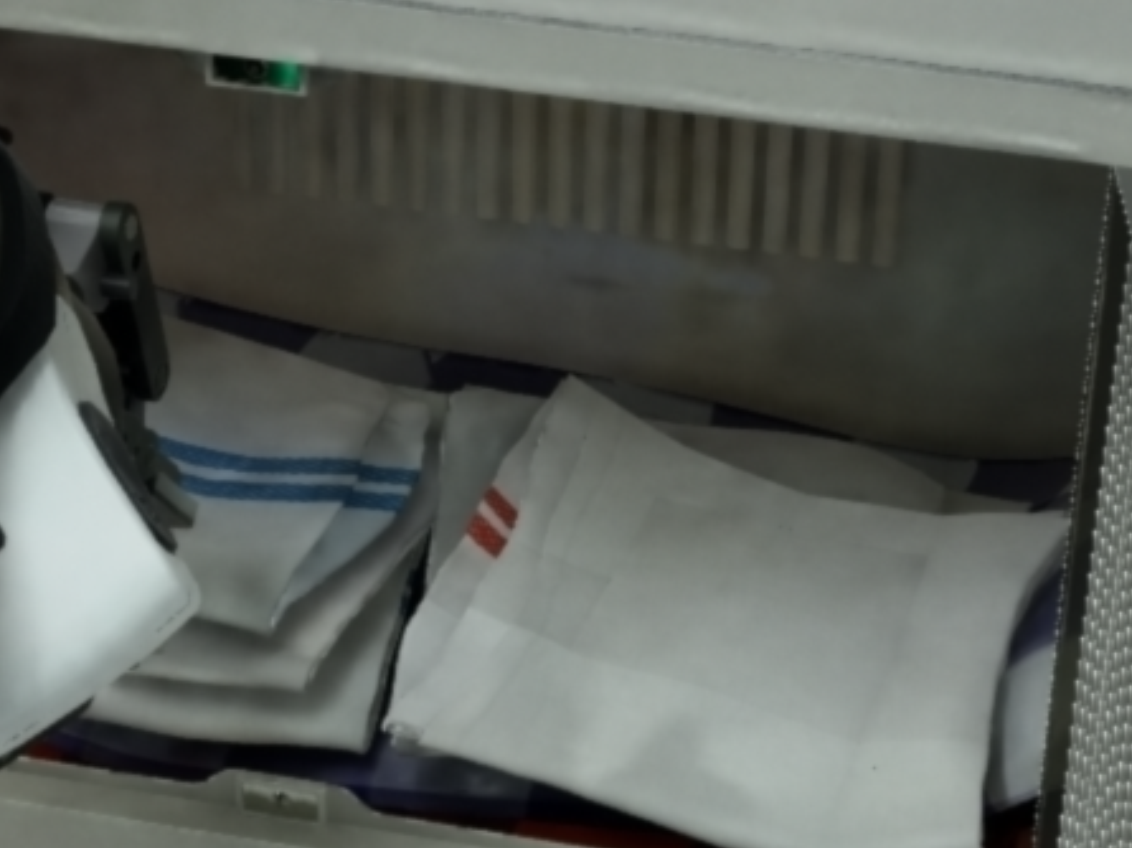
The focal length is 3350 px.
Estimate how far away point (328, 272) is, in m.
1.066
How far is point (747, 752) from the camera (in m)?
0.832
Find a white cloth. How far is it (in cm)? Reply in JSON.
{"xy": [772, 602], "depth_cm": 87.5}
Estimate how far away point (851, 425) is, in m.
1.054
